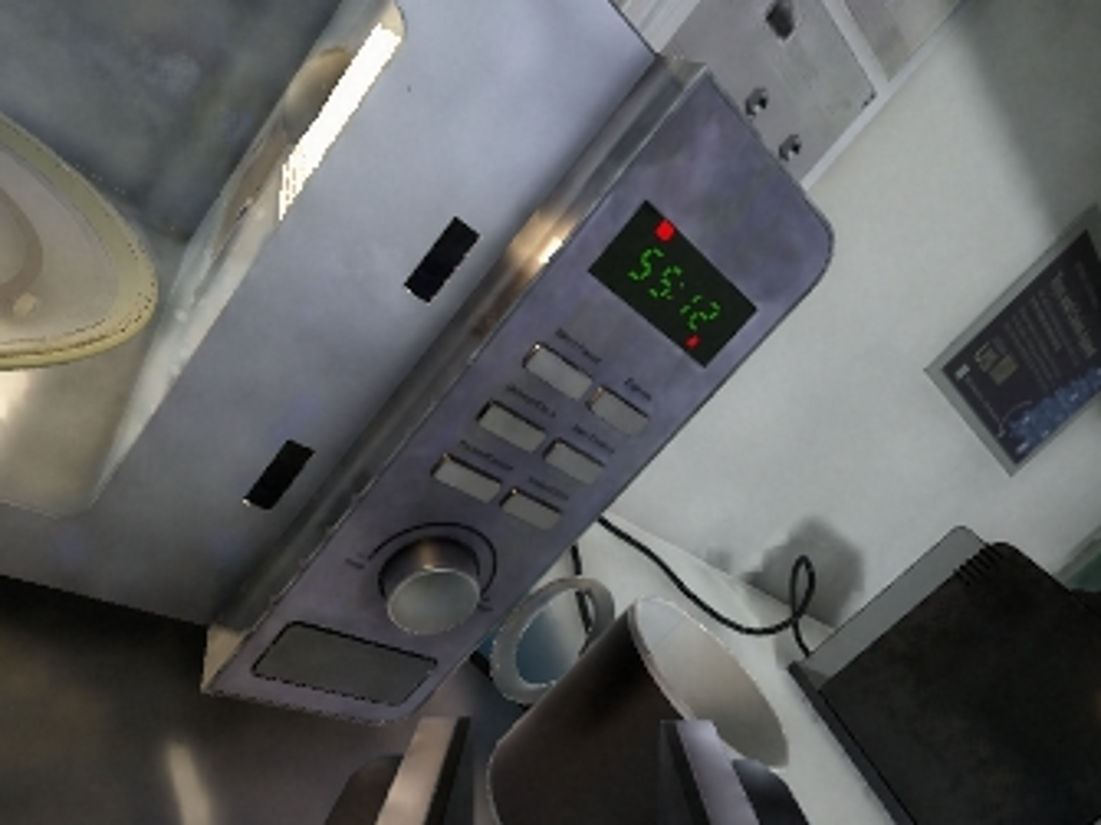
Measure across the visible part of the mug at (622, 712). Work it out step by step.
Real size ~ 12.7 cm
Endpoints: (496, 822), (714, 634)
Size in pixels = sqrt((714 - 496)**2 + (822 - 634)**2) = 288 px
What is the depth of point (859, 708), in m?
0.629
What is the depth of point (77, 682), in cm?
21.0
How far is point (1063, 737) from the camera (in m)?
0.518
